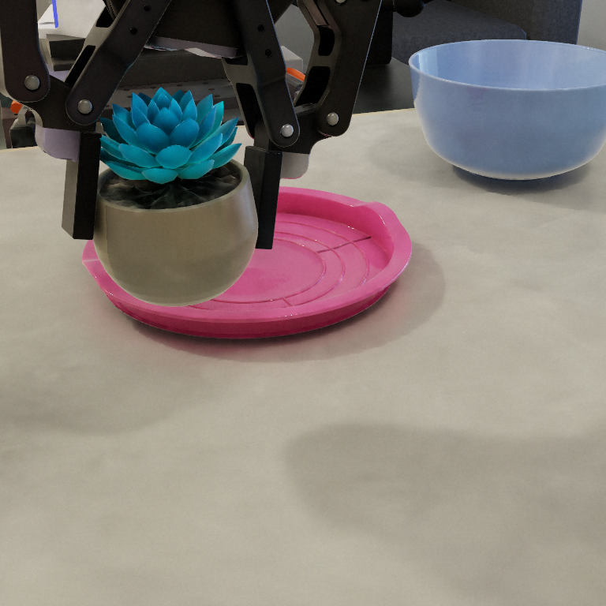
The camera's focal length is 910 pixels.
Prompt: In this picture, how far from the camera is the spot at pixel x=428, y=480?
Response: 33.6 cm

Prompt: in the picture how much farther away the blue bowl at x=479, y=108 is than the spot at pixel x=436, y=428
Response: 20.0 cm

Prompt: The spot at pixel x=537, y=281: more than 28 cm from the lens or not? Answer yes or no.
Response: yes

Prompt: hey which is further back, the spot at pixel x=574, y=383 or the spot at pixel x=323, y=295
Response: the spot at pixel x=323, y=295

Prompt: Tell me the distance from the camera to the spot at pixel x=150, y=151.
Response: 31.5 cm

Prompt: Estimate the distance from the camera to the spot at pixel x=93, y=362.
Response: 41.4 cm

Prompt: How far would I have to move to get from the spot at pixel x=428, y=480 to the blue bowl at x=479, y=108 in a straight line?
Response: 30.2 cm

Prompt: Taking depth into account, what's the distance between the spot at pixel x=93, y=362 and the spot at pixel x=574, y=383?
Response: 21.4 cm

